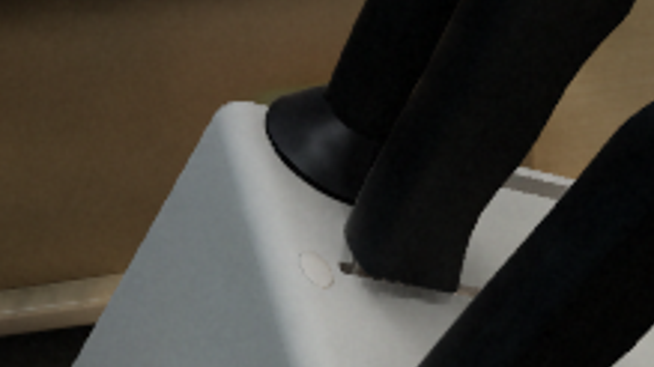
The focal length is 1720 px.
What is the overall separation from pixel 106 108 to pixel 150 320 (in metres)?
0.12

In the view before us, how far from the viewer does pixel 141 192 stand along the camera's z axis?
373 mm

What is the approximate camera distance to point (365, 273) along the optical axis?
211mm

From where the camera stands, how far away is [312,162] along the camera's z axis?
0.733 ft

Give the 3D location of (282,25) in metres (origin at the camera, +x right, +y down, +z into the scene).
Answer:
(-0.009, -0.032, 0.347)

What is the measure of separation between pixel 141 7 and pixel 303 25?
1.27 inches

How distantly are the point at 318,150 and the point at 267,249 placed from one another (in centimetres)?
1.8

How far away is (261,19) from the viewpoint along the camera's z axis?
0.34 metres

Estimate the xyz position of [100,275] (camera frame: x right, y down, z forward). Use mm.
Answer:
(-51, 21, 389)

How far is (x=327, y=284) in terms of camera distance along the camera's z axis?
20.9cm

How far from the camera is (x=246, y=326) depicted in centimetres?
21.2

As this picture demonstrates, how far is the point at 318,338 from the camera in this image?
0.20 metres

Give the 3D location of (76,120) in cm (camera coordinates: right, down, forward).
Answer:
(-5.1, -1.3, 35.8)

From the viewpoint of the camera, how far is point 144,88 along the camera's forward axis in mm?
354

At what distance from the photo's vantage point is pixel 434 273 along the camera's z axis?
0.21 m

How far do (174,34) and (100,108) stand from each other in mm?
24

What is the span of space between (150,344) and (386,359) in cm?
4.6
